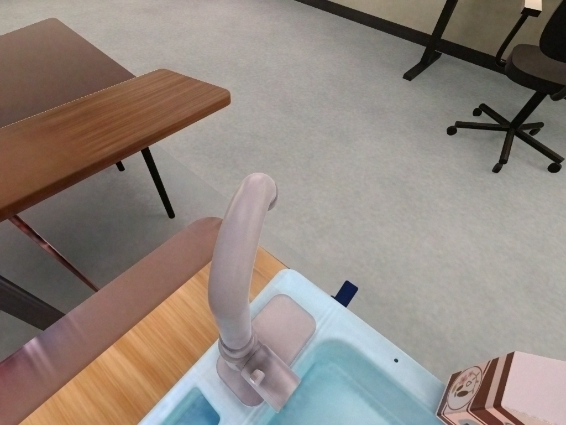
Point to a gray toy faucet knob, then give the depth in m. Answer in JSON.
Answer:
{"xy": [270, 382], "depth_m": 0.180}

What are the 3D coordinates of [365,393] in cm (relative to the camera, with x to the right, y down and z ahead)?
(7.9, 17.5, 27.1)

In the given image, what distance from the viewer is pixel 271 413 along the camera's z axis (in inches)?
9.35

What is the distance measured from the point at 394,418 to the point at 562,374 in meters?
0.154

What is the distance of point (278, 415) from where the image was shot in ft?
0.835

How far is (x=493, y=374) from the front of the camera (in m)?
0.183

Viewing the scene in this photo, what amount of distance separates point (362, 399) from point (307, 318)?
0.106 meters

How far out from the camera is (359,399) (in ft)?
0.883

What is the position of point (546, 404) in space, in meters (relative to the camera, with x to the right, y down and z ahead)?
(0.140, 0.102, 0.148)

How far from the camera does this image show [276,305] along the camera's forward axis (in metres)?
0.252

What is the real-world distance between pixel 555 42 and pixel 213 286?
1791 mm

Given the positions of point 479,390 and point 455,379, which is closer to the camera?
point 479,390

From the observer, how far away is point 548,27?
3.872 feet

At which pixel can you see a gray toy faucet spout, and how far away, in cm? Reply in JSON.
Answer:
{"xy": [256, 199], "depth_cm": 13.2}

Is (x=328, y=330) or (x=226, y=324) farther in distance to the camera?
(x=328, y=330)

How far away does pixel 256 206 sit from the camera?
0.428ft

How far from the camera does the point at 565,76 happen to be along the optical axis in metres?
1.344

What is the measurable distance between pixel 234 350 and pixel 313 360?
0.130 metres
